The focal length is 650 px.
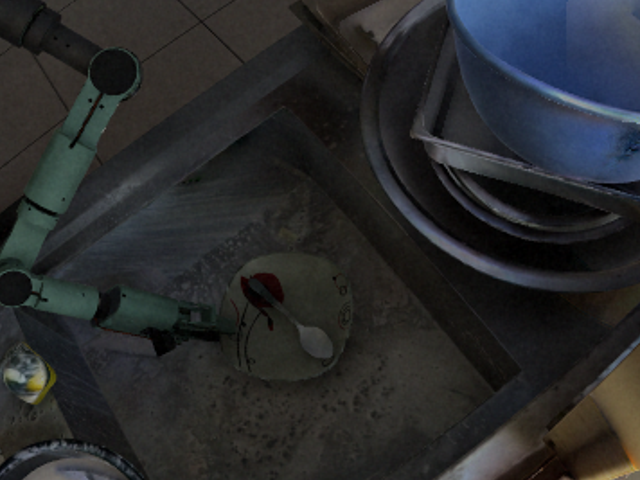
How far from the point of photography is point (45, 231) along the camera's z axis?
79.9 cm

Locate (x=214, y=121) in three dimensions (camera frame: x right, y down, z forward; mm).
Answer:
(-155, -177, 947)

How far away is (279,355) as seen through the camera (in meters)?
0.98

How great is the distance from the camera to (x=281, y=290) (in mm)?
1029

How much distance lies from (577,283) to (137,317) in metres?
0.56

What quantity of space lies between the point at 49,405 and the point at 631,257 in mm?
764

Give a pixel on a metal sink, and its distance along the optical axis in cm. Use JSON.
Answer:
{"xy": [223, 189], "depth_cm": 99.5}

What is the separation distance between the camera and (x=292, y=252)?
40.07 inches

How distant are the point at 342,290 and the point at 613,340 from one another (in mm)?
533

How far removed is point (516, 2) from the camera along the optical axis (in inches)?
27.73

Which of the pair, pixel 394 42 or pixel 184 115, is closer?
pixel 394 42

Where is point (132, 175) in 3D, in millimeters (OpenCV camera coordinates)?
(-276, -97, 928)

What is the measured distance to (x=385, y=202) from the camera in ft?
2.77

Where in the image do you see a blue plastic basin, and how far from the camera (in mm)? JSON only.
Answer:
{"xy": [588, 103], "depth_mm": 484}

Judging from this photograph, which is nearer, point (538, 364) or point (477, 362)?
point (538, 364)

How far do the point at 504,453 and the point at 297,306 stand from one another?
22.54 inches

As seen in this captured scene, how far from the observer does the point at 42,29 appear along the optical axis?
76.7cm

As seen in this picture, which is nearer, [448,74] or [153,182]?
[448,74]

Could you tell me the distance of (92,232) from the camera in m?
0.91
